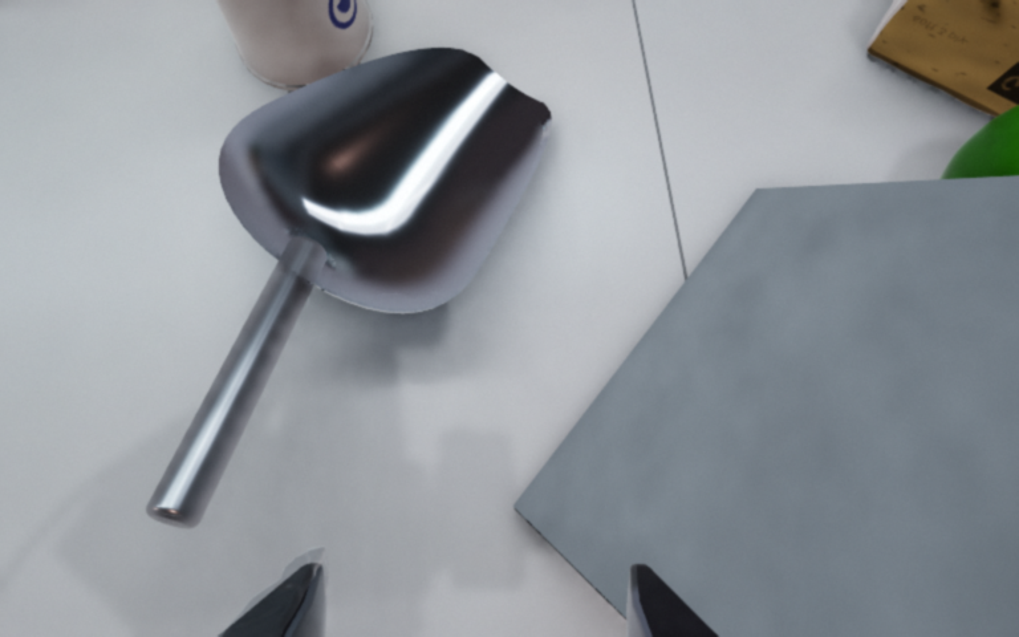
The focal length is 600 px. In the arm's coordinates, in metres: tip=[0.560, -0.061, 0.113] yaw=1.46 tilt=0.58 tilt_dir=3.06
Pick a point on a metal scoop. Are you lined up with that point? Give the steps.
Metal scoop: at (373, 190)
Where the gripper would land: (511, 509)
Gap right in the image ≈ -0.069 m
Gap up in the image ≈ 0.154 m
Image right, in the arm's axes = (cos(yaw), sin(yaw)) = (cos(1.46), sin(1.46)) = (0.111, 0.994)
Image up, in the arm's axes = (-sin(yaw), cos(yaw)) = (-0.994, 0.111)
Move = gap right · image right + gap up · image up = -0.069 · (0.111, 0.994) + 0.154 · (-0.994, 0.111) = (-0.161, -0.051) m
New position = tip + move = (0.560, -0.061) + (-0.161, -0.051) = (0.399, -0.112) m
Distance to move = √((-0.161)² + (-0.051)²) = 0.169 m
Lined up (within 0.02 m)? 0.169 ≥ 0.02, so no
